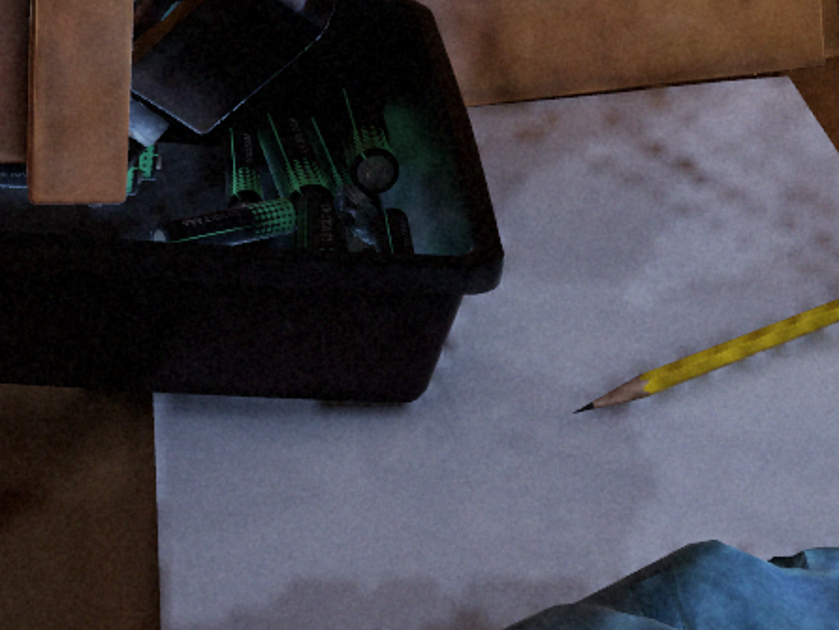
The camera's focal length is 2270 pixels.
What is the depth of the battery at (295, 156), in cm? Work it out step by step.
Real size ≈ 1.5 cm
Opposite edges: (269, 168), (314, 149)
Size in pixels = sqrt((314 - 269)^2 + (168 - 149)^2) = 49 px
Depth = focal length * real size / size in pixels = 2270 * 1.5 / 49 = 69.5 cm
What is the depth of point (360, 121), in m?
0.677
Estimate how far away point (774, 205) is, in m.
0.679
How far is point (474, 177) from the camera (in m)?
0.606
